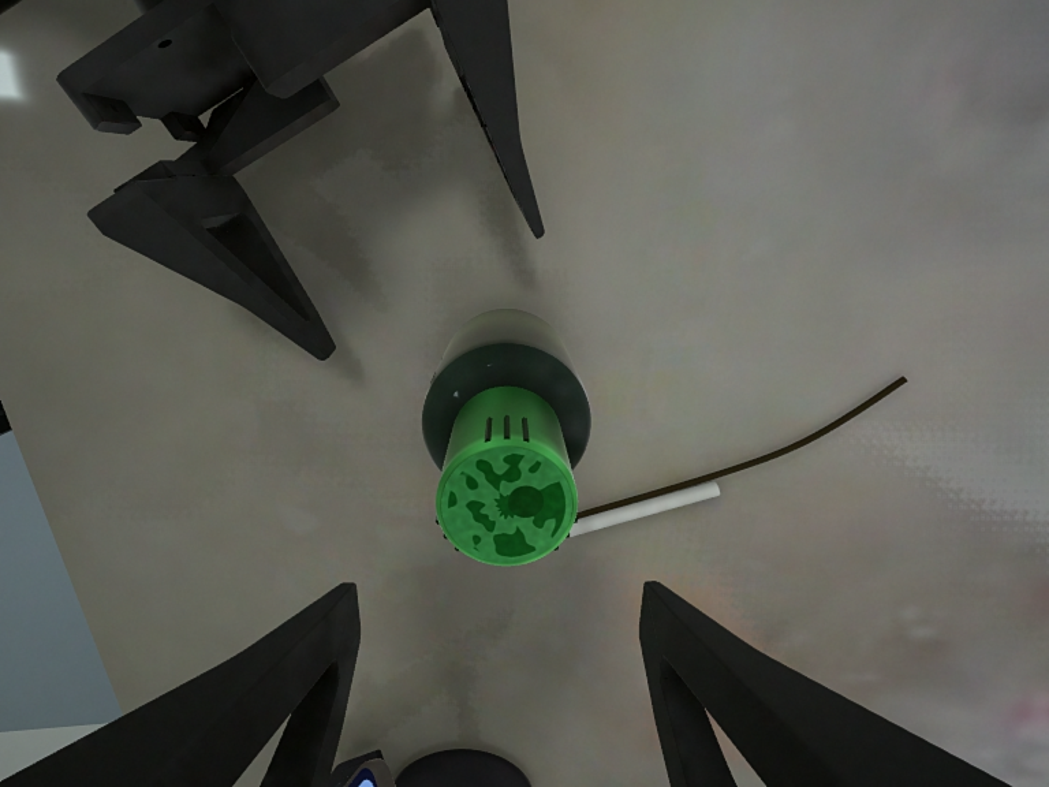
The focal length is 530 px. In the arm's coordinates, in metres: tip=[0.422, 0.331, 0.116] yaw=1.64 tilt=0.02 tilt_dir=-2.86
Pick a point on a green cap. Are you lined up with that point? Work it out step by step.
Green cap: pixel (504, 459)
Going straight down, the gripper lands at: (502, 531)
Error right in the image ~ 0.000 m
Error up in the image ~ 0.021 m
Image right, in the arm's axes = (cos(yaw), sin(yaw)) = (cos(1.64), sin(1.64)) = (-0.069, 0.998)
Image up, in the arm's axes = (-sin(yaw), cos(yaw)) = (-0.998, -0.069)
Move = error right * image right + error up * image up = 0.000 * (-0.069, 0.998) + 0.021 * (-0.998, -0.069) = (-0.021, -0.001) m
New position = tip + move = (0.422, 0.331) + (-0.021, -0.001) = (0.401, 0.330) m
Length of the move = sqrt((-0.021)**2 + (-0.001)**2) = 0.021 m
Lined up (within 0.02 m)? 0.021 >= 0.02, so no
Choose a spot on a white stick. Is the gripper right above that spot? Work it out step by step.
White stick: pixel (667, 503)
Going straight down, the gripper lands at: (502, 531)
Error right in the image ~ 0.086 m
Error up in the image ~ -0.064 m (measured parallel to the ground, though from here the point appears above the landing spot)
Image right, in the arm's axes = (cos(yaw), sin(yaw)) = (cos(1.64), sin(1.64)) = (-0.069, 0.998)
Image up, in the arm's axes = (-sin(yaw), cos(yaw)) = (-0.998, -0.069)
Move = error right * image right + error up * image up = 0.086 * (-0.069, 0.998) + (-0.064) * (-0.998, -0.069) = (0.058, 0.090) m
New position = tip + move = (0.422, 0.331) + (0.058, 0.090) = (0.480, 0.421) m
Length of the move = sqrt(0.058**2 + 0.090**2) = 0.107 m
Lined up (within 0.02 m)? 0.107 >= 0.02, so no
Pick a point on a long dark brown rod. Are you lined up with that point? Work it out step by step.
Long dark brown rod: pixel (813, 436)
Going straight down, the gripper lands at: (502, 531)
Error right in the image ~ 0.159 m
Error up in the image ~ -0.028 m (measured parallel to the ground, though from here the point appears above the landing spot)
Image right, in the arm's axes = (cos(yaw), sin(yaw)) = (cos(1.64), sin(1.64)) = (-0.069, 0.998)
Image up, in the arm's axes = (-sin(yaw), cos(yaw)) = (-0.998, -0.069)
Move = error right * image right + error up * image up = 0.159 * (-0.069, 0.998) + (-0.028) * (-0.998, -0.069) = (0.017, 0.161) m
New position = tip + move = (0.422, 0.331) + (0.017, 0.161) = (0.439, 0.492) m
Length of the move = sqrt(0.017**2 + 0.161**2) = 0.162 m
Lined up (within 0.02 m)? 0.162 >= 0.02, so no
